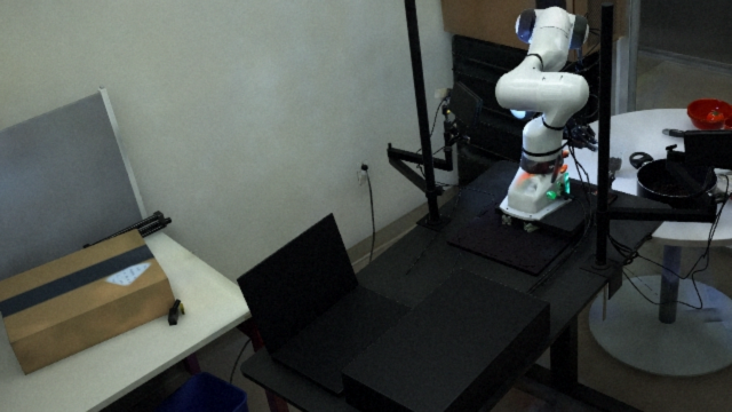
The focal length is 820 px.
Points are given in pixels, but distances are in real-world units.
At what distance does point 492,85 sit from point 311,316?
1869mm

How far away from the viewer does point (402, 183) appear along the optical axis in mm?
3939

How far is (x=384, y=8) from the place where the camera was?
3504 mm

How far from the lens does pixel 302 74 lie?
10.913 ft

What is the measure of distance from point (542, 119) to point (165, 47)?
1.38m

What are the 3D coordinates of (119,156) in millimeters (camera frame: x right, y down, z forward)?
(-866, -175, 2871)

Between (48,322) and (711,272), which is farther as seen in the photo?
(711,272)

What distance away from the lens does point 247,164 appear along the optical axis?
3.29 m

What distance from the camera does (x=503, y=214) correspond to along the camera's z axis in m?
2.42

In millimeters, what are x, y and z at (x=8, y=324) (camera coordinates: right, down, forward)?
(-1053, 349, 2407)

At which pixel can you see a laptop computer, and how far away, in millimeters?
(294,303), 2110 millimeters

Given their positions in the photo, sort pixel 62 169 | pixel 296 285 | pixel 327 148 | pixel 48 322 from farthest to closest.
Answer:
pixel 327 148
pixel 62 169
pixel 48 322
pixel 296 285

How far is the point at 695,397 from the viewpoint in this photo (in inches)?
115.10

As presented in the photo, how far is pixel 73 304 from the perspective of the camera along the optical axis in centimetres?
244.6

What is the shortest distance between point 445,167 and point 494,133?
4.357ft

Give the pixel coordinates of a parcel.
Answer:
[47, 306]

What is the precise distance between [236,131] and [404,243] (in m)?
1.07

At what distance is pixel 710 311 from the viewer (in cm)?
325.0

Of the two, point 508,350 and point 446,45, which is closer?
point 508,350
